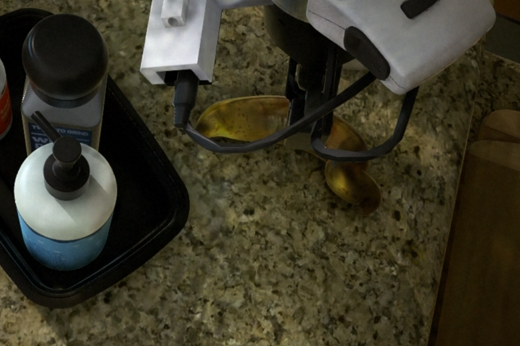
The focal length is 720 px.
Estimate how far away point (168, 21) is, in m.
0.39
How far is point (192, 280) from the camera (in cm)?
57.5
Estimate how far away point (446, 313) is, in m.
0.69
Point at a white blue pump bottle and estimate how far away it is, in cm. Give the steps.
Pixel: (88, 220)
Edges: (16, 205), (114, 207)
Span in pixels = √((114 − 16)² + (207 − 205)²) = 98 px
Actual span ≈ 6.2 cm
Depth = focal length × actual span / span in pixels = 720 × 6.2 / 98 = 45.6 cm
